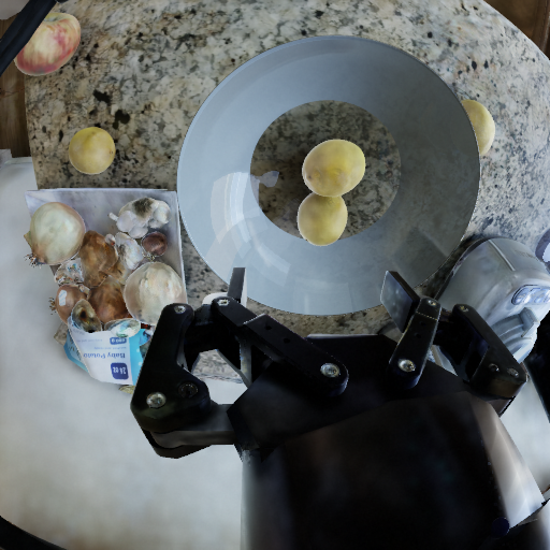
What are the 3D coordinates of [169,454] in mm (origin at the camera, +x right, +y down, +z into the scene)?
(-34, 58, 69)

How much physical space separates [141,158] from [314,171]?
214 millimetres

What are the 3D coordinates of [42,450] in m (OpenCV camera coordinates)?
(-0.379, 0.286, 0.252)

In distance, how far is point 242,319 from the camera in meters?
0.102

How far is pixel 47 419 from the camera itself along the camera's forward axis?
294mm

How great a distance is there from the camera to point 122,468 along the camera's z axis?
0.287m

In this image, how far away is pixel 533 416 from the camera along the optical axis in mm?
442

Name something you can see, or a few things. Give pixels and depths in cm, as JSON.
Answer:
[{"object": "shallot", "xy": [158, 247], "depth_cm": 32.7}, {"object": "onion", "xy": [58, 219], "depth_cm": 26.1}, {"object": "round yellow fruit", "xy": [92, 150], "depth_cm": 22.8}, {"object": "garlic bulb", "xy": [128, 247], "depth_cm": 32.4}]

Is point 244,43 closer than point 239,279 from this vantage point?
No

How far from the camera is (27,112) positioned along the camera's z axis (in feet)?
0.700

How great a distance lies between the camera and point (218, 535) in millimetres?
247

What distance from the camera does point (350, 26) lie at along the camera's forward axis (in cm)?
18.6

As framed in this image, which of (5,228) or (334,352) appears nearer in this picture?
(334,352)

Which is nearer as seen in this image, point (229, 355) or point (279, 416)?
point (279, 416)

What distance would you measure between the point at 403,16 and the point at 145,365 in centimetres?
36.6

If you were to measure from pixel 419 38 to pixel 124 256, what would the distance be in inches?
17.92

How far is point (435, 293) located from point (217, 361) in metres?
0.420

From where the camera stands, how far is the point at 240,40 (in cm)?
20.1
